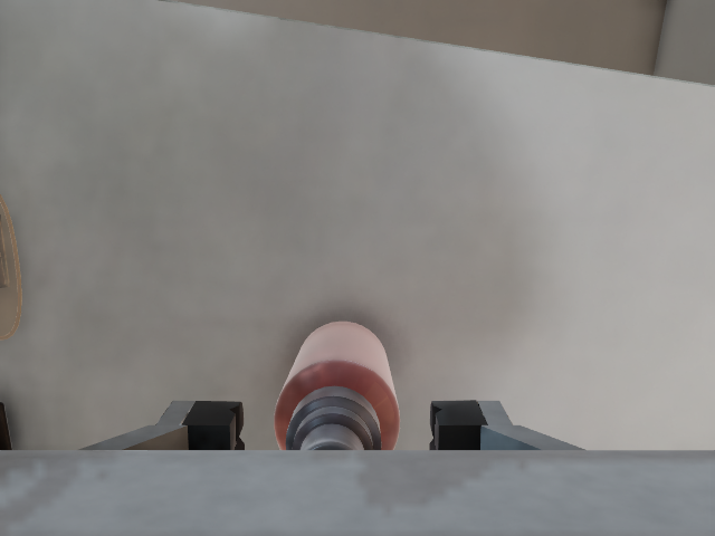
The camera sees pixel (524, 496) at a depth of 4.0 in.
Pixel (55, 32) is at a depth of 9.7 in.
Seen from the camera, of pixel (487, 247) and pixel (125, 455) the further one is pixel (487, 247).
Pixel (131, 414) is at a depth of 10.0 in.
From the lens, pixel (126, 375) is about 9.9 in away.
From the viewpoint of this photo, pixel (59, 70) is 9.7 in away.
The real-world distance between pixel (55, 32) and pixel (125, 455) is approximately 7.0 in.
